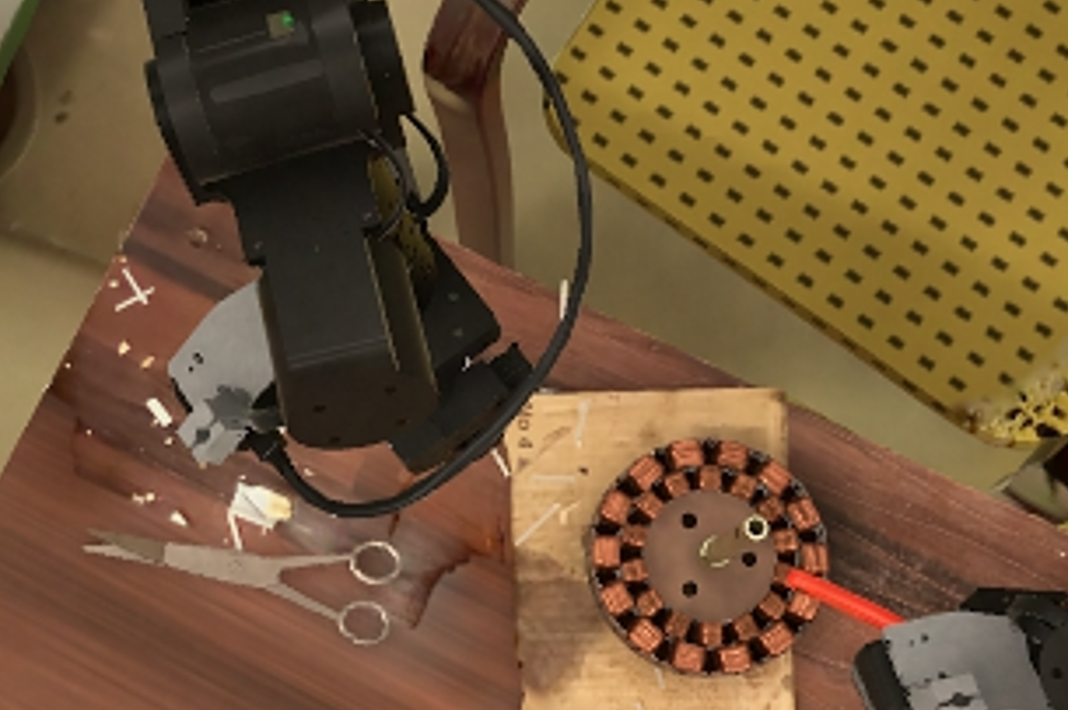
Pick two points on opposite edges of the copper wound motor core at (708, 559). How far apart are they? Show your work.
True span ≈ 13.2 cm
Edge pixels: (621, 472), (792, 643)
Apparent span = √((792 − 621)² + (643 − 472)²) = 242 px
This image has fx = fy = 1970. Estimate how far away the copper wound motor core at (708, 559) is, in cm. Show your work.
Distance = focal length × true span / apparent span = 1970 × 13.2 / 242 = 107.5 cm
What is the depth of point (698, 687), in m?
1.113
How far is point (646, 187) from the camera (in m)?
1.444
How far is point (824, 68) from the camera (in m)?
1.438
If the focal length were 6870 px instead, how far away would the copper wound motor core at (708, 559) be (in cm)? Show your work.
Distance = focal length × true span / apparent span = 6870 × 13.2 / 242 = 374.7 cm
